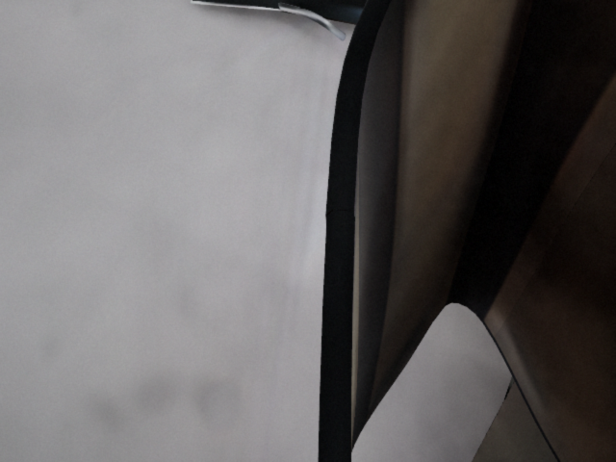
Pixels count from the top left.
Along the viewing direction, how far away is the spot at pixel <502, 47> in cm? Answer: roughly 15.9 cm
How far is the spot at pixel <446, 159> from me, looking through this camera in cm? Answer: roughly 15.8 cm
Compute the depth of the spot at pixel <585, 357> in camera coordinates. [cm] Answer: roughly 22.8 cm
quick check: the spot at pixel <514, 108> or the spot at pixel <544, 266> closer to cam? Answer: the spot at pixel <514, 108>
